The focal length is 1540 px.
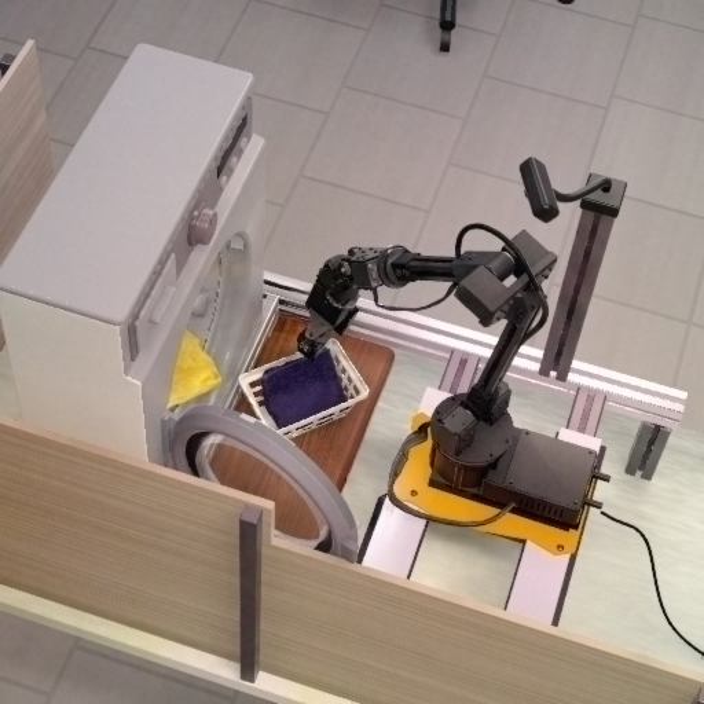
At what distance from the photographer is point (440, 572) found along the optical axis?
205.7cm

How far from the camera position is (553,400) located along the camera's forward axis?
2232 mm

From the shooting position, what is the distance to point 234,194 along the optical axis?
1.75 m

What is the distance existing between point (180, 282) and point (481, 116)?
204.7 centimetres

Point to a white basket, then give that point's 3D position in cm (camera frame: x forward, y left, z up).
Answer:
(250, 376), at (199.9, 13.1, -3.1)

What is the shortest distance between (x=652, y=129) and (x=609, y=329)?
61.2cm

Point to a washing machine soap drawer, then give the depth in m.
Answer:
(167, 283), 1.609 m

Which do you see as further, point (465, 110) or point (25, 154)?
point (465, 110)

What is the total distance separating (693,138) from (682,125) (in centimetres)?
4.4

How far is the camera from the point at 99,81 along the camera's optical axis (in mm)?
3592

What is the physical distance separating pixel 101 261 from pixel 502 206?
6.504 ft

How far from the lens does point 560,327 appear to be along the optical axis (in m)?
1.96

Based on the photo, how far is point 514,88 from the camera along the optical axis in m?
3.66

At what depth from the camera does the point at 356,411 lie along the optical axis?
2.04m

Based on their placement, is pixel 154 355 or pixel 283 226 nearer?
pixel 154 355

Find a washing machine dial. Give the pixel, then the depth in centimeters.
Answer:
(198, 228), 164.4 centimeters

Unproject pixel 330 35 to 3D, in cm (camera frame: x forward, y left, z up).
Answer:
(373.0, 5.2, 76.9)

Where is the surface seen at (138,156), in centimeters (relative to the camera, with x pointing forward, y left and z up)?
(164.5, 22.9, 21.0)

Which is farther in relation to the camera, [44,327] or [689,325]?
[689,325]

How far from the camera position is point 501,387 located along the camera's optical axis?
5.882 ft
